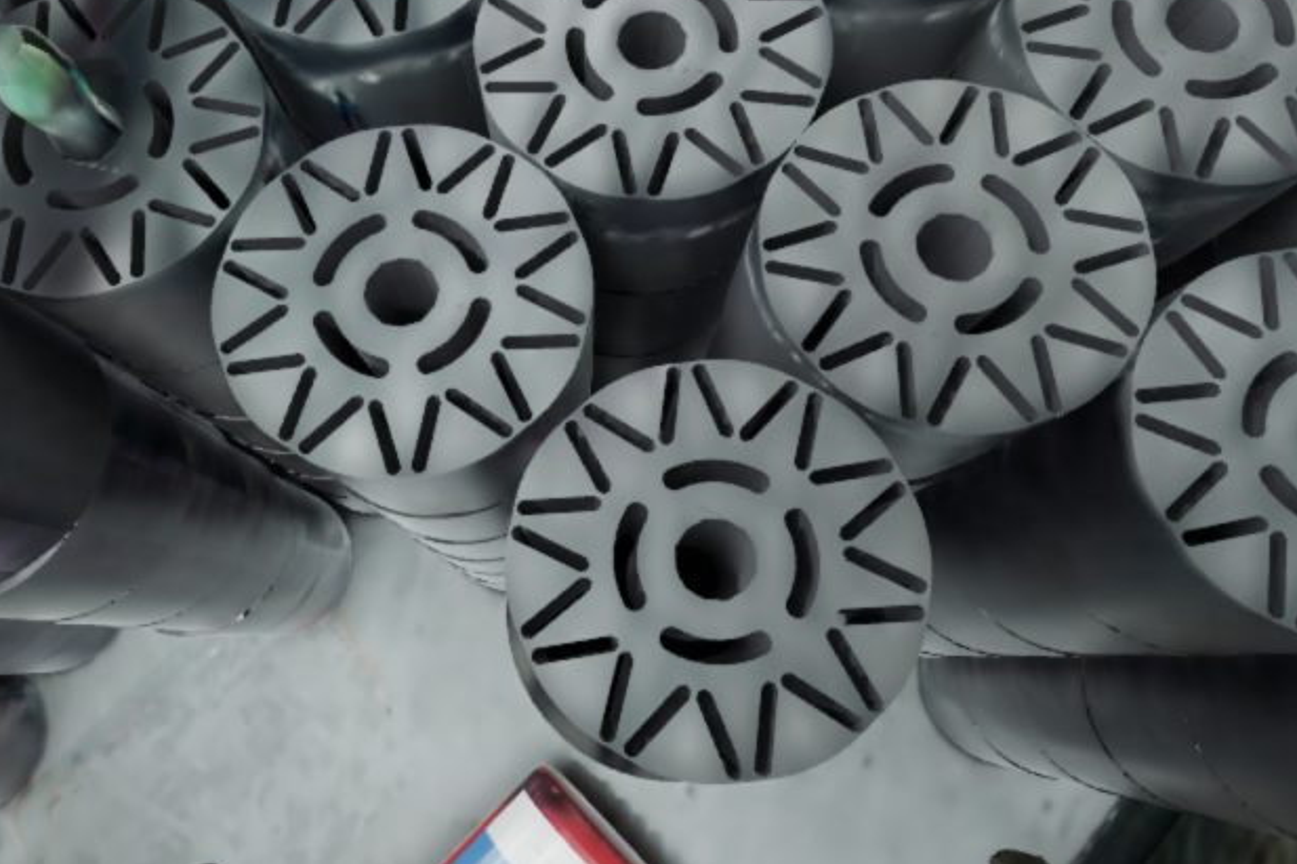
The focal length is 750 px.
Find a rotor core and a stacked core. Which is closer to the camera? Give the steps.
Rotor core: at (827, 528), depth ≈ 13.2 cm
Stacked core: at (141, 486), depth ≈ 19.8 cm
Compare the depths: 13.2 < 19.8
Answer: rotor core
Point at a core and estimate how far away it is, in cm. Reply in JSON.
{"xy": [1195, 34], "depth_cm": 16.2}
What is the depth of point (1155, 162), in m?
0.147
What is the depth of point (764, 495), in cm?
13.4
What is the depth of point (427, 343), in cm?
14.3
